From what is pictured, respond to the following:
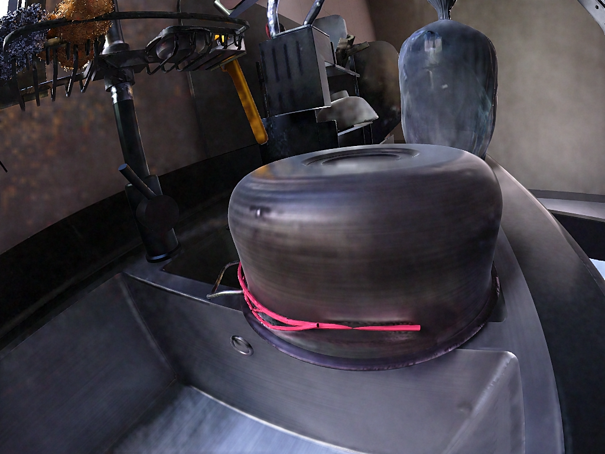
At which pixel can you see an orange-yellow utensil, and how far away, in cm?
(237,77), 32.6 cm

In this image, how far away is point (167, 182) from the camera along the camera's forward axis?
0.418m

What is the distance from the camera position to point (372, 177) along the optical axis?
0.121m

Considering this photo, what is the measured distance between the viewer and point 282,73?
445 mm

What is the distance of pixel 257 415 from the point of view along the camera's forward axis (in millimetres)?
283

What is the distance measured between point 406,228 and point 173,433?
38.1cm

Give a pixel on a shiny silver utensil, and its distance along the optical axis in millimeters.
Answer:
(274, 6), 393 millimeters

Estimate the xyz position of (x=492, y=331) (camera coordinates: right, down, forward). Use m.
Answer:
(0.119, 0.065, 0.132)

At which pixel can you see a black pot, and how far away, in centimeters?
[379,250], 11.0 centimeters

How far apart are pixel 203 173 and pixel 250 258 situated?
0.395 m

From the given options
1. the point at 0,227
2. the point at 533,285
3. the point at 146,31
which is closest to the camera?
the point at 533,285

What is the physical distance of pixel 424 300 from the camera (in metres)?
0.120

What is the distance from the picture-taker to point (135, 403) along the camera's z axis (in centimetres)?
28.0

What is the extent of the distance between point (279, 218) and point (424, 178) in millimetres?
71

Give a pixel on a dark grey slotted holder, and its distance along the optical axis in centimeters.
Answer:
[308, 49], 40.8 centimeters

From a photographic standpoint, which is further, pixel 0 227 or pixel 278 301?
pixel 0 227

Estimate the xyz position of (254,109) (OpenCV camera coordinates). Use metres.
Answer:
(-0.064, -0.158, 0.336)

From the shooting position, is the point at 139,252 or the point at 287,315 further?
the point at 139,252

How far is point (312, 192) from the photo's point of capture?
4.87 inches

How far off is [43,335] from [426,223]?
0.372 meters

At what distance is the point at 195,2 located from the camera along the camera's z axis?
395mm
